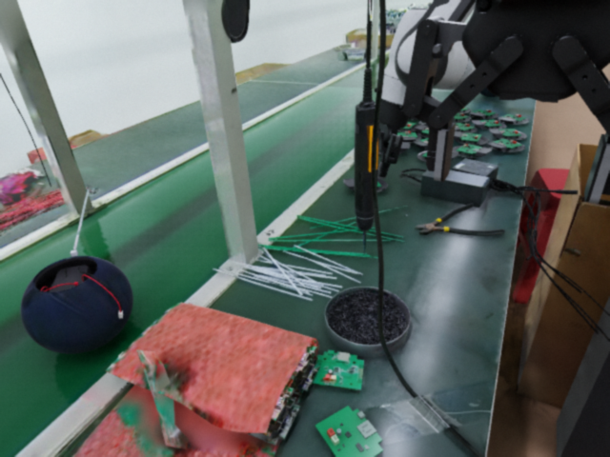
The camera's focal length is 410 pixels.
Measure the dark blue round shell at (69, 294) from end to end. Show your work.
Physical span: about 13.2 cm
Edge pixels: (50, 263), (102, 345)
Apparent span = sqrt((102 - 50)^2 + (345 - 263)^2) = 97 px
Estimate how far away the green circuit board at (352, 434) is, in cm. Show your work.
Physical span: about 5.0 cm
Edge pixels: (330, 450), (370, 423)
Apparent span = sqrt((370 - 330)^2 + (450 - 423)^2) = 48 px
Distance from the camera = focal length * physical span / apparent span = 410 * 5.0 / 48 = 42.7 cm
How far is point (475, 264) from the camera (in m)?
0.677
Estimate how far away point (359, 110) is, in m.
0.524
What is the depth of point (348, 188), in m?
0.949
